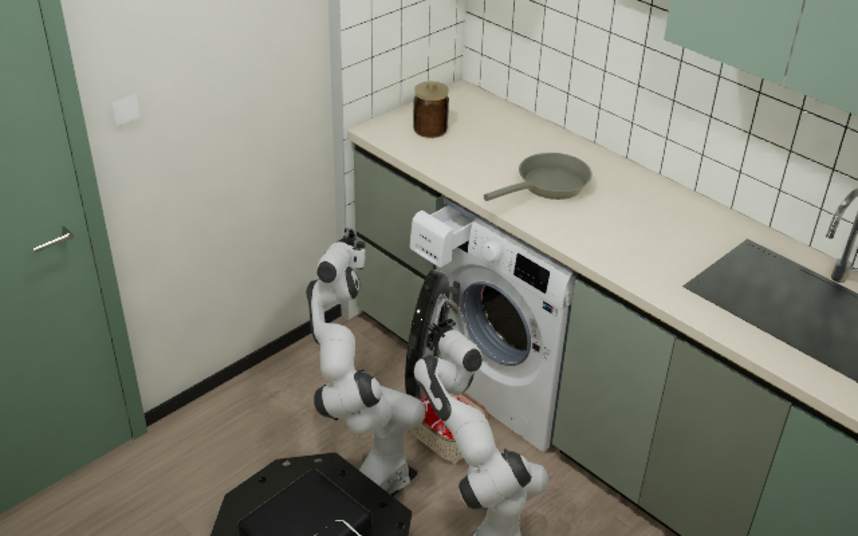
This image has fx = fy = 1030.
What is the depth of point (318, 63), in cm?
370.9
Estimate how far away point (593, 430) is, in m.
3.598
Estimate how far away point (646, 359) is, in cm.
325.2
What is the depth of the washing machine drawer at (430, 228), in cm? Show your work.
True span: about 18.5 cm
Endpoints: (413, 218), (458, 245)
Span in pixels = sqrt((458 - 413)^2 + (245 - 218)^2) = 52 px
Depth = focal length * true span / span in pixels = 1030 * 18.5 / 52 = 366.4 cm
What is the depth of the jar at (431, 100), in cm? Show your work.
True span: about 21.3 cm
Endpoints: (431, 80), (431, 138)
Span in pixels = 138 - 80 = 58 px
Depth = focal length * true span / span in pixels = 1030 * 21.3 / 58 = 378.3 cm
